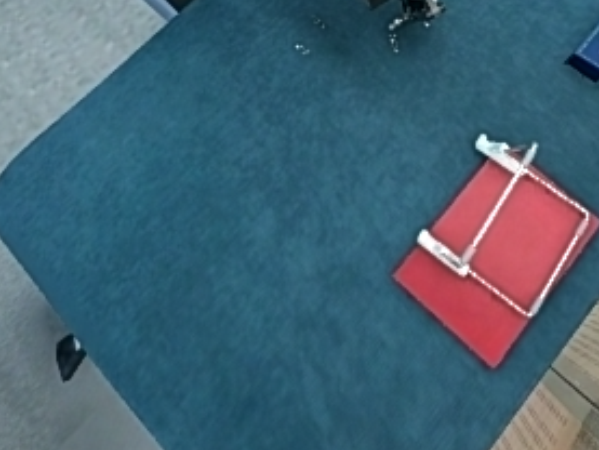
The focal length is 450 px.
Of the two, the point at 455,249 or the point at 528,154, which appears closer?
the point at 528,154

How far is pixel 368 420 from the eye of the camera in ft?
1.928

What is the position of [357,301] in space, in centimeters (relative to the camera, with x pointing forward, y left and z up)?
(59.7, -8.2, -8.7)

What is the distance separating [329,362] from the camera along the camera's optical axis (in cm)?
60.4

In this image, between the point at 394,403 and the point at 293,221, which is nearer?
the point at 394,403

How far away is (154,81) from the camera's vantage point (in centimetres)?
69.6

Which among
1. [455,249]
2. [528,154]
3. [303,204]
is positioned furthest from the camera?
[303,204]

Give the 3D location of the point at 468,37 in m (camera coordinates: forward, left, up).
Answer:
(0.570, -0.244, 0.270)

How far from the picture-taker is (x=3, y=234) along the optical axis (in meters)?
0.735

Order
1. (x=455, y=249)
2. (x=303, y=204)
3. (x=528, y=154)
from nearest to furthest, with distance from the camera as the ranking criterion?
(x=528, y=154)
(x=455, y=249)
(x=303, y=204)

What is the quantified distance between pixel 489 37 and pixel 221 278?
494 mm

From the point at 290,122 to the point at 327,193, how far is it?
0.382ft

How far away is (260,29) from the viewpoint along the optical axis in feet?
2.156

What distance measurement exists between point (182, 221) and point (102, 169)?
14.5 centimetres

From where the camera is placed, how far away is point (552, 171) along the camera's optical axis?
0.533m

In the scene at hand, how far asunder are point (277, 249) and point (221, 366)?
0.149 meters

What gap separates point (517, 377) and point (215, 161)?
18.78 inches

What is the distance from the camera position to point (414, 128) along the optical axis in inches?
23.09

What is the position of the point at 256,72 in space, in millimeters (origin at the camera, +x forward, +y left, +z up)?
(654, 59, 230)

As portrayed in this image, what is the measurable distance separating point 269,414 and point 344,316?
0.137m

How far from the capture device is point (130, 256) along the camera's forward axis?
68.3 centimetres

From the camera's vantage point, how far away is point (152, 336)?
0.667 metres
